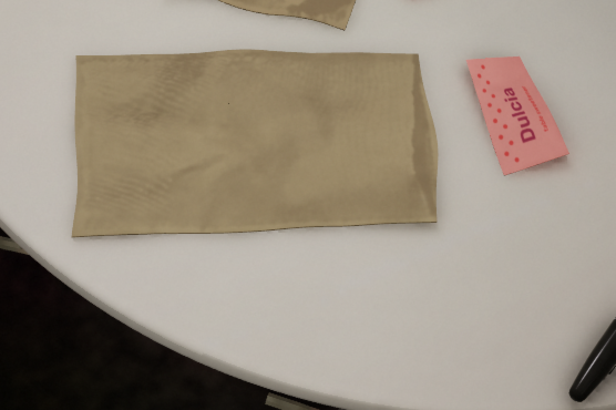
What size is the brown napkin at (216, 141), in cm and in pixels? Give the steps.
Physical size ≈ 17.2 cm
Endpoints: (75, 145), (436, 135)
Apparent size = √((436 - 75)² + (145 - 135)²) = 361 px
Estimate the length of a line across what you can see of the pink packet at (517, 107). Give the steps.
Physical size ≈ 3.1 cm
Endpoints: (484, 118), (542, 99)
Apparent size = √((542 - 484)² + (118 - 99)²) = 61 px
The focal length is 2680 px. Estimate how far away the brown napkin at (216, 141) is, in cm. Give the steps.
Depth = focal length × physical size / apparent size = 2680 × 17.2 / 361 = 127.7 cm
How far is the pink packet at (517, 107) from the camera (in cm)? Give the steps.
Depth = focal length × physical size / apparent size = 2680 × 3.1 / 61 = 136.2 cm
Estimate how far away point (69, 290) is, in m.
2.030
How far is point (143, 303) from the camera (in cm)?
123.1
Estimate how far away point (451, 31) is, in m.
1.313
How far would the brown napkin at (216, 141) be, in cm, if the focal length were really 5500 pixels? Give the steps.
Depth = focal length × physical size / apparent size = 5500 × 17.2 / 361 = 262.0 cm
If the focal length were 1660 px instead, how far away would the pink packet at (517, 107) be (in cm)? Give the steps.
Depth = focal length × physical size / apparent size = 1660 × 3.1 / 61 = 84.4 cm
